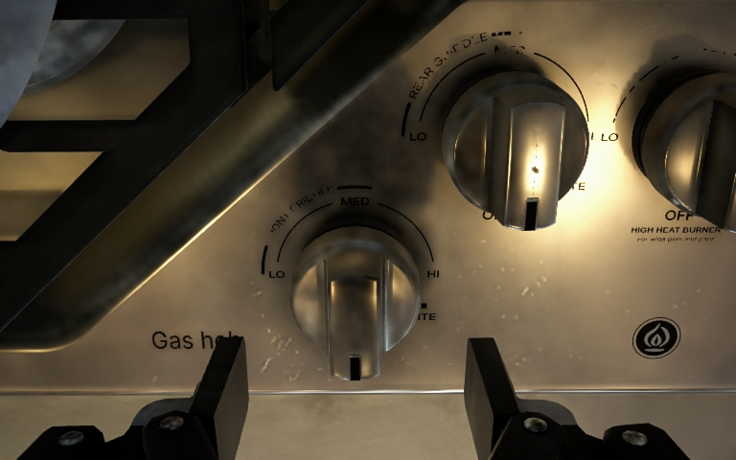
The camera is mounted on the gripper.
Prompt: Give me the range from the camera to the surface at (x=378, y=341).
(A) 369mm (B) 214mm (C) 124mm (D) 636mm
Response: B

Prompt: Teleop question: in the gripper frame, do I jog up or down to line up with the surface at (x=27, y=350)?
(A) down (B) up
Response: A

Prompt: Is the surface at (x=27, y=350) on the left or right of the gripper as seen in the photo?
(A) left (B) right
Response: A

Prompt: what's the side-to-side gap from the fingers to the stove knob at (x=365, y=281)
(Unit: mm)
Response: 3mm right

